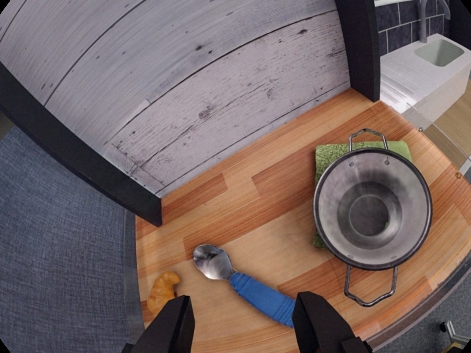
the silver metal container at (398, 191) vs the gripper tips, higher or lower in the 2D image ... higher
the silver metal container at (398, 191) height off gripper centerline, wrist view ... 0.048 meters up
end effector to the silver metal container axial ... 0.051 meters
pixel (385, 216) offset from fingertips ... 0.120 meters right, 0.027 meters up and 0.050 meters forward
